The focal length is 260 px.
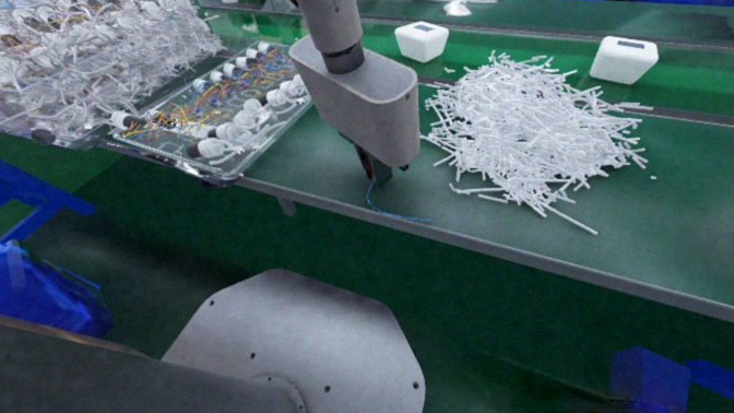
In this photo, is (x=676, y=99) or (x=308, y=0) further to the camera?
(x=676, y=99)

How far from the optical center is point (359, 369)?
568 mm

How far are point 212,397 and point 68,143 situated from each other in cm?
54.3

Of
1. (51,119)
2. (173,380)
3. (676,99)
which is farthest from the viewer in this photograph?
(676,99)

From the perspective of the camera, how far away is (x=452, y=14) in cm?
81.8

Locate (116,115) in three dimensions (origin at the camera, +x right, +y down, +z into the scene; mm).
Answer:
(-424, -155, 468)

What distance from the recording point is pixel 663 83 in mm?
515

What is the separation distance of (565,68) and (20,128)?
109.9cm

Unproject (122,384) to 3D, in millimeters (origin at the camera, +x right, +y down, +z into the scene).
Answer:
(-178, 130, 202)

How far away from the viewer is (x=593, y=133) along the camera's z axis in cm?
34.8

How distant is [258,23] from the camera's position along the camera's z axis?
0.880m

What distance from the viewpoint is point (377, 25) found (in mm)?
807

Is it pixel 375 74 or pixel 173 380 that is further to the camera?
pixel 173 380

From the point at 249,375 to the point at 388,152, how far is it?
59.7 cm

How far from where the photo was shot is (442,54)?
2.167 ft

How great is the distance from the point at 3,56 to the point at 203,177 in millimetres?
468

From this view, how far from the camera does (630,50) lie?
484 millimetres

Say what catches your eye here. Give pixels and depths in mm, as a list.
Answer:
- clear tray [260,133]: 398 mm
- white box [419,38]: 584 mm
